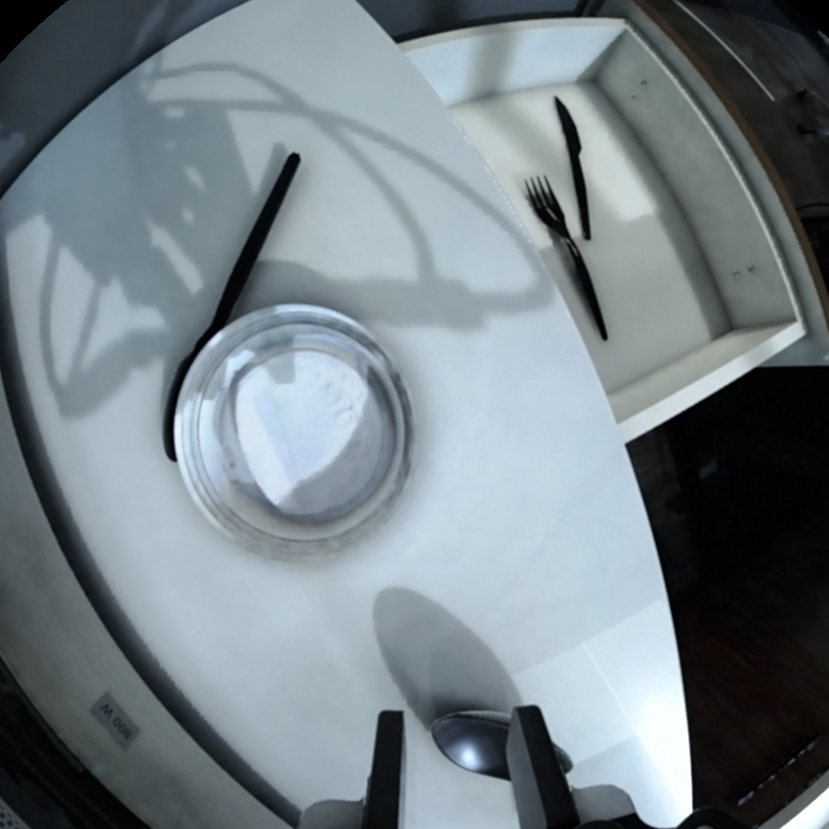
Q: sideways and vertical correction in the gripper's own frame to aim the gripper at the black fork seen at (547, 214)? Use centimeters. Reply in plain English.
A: The alignment correction needed for the black fork seen at (547, 214) in the end effector's frame is 9.1 centimeters right and 23.9 centimeters up.
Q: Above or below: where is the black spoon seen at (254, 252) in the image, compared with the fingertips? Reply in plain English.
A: The black spoon seen at (254, 252) appears above the fingertips in the image.
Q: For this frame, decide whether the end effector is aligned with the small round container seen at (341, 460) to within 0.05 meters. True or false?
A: false
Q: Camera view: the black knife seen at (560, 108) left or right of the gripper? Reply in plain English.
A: With the gripper as reference, the black knife seen at (560, 108) sits to the right.
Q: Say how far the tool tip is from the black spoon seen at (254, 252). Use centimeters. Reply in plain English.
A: The separation between the fingertips and the black spoon seen at (254, 252) measures 17.7 centimeters.
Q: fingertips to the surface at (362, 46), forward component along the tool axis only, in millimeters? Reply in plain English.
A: The approach depth from the fingertips to the surface at (362, 46) is about 75 millimeters.
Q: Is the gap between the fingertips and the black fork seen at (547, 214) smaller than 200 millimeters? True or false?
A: false
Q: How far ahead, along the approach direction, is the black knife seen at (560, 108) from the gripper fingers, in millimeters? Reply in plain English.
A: The fingertips would come level with the black knife seen at (560, 108) after a forward move of 223 millimeters.
